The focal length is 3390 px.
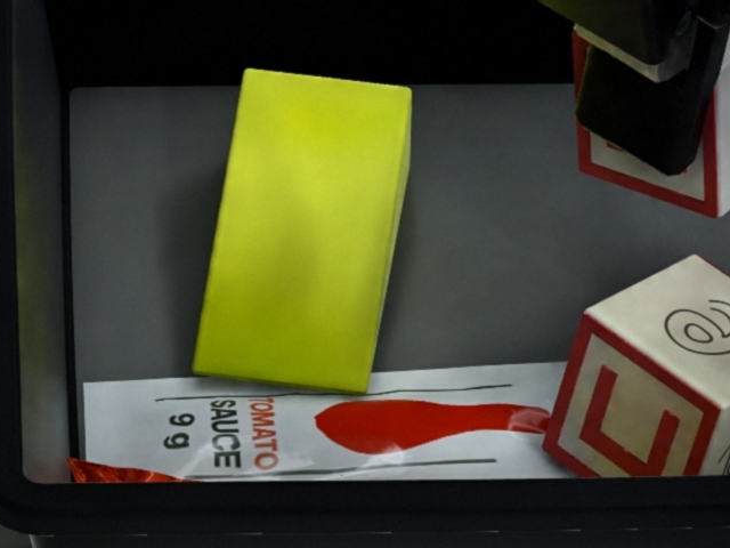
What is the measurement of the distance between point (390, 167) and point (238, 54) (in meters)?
0.057

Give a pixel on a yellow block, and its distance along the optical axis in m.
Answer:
(267, 300), 0.573 m

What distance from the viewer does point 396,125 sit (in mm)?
589

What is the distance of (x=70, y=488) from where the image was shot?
1.579 feet

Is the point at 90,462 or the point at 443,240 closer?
the point at 90,462

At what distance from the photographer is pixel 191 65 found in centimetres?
63.0

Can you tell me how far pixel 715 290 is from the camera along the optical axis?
1.803 ft

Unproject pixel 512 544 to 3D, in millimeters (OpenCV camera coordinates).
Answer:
(22, 40, 498)

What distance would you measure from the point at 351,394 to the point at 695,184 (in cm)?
6.7

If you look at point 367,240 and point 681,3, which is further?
point 367,240

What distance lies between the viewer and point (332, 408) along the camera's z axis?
56.2 centimetres

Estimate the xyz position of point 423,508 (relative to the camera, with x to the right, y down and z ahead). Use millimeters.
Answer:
(8, 33, 482)

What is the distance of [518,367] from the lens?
0.575 meters

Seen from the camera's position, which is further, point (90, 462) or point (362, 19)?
point (362, 19)

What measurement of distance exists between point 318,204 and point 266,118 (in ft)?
0.064

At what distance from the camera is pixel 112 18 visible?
62.3 centimetres

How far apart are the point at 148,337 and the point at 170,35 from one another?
0.072m

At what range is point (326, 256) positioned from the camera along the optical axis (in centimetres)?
57.7
